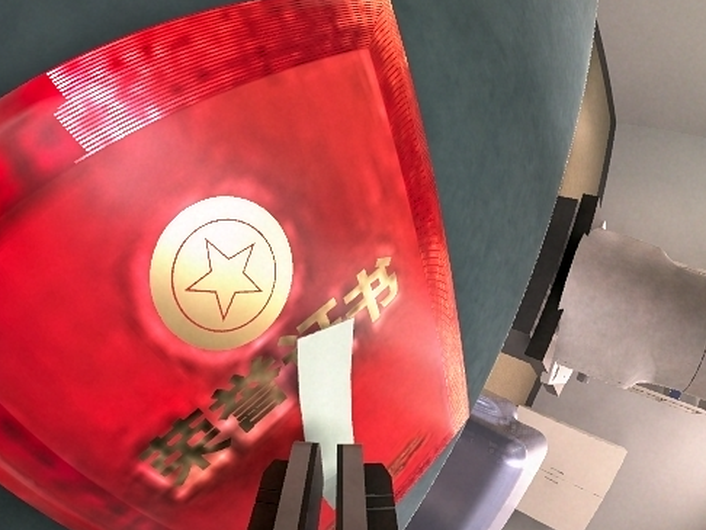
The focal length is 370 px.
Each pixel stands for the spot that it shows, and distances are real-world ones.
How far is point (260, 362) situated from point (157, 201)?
0.151 ft

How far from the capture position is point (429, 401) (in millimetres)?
153

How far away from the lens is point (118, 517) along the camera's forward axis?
0.06 meters

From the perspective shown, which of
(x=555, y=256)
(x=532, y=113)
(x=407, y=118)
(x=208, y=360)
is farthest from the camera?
(x=555, y=256)

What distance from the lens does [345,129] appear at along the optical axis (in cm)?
8.7

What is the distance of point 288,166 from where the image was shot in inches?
3.10

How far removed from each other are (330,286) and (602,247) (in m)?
0.29

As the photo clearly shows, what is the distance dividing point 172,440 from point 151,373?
0.02 meters

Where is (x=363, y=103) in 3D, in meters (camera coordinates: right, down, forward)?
(0.003, -0.042, 0.088)

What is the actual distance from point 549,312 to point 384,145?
25.3cm

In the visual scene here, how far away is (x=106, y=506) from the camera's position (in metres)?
0.06

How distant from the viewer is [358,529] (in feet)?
0.21

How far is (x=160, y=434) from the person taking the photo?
0.232 ft

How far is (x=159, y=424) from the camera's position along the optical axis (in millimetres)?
70

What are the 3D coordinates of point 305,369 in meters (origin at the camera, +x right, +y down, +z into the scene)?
(-0.013, 0.028, 0.095)

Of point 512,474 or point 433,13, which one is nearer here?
point 433,13

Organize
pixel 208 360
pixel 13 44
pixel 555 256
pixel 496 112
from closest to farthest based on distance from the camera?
pixel 13 44 → pixel 208 360 → pixel 496 112 → pixel 555 256

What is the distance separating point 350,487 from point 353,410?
0.141 feet

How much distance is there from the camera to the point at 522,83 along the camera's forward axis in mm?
166

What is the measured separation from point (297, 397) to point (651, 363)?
301 mm

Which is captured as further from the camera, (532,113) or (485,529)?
(485,529)

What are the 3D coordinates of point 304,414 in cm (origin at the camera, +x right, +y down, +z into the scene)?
(-1.4, 4.3, 10.0)

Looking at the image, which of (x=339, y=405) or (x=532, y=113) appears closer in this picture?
(x=339, y=405)
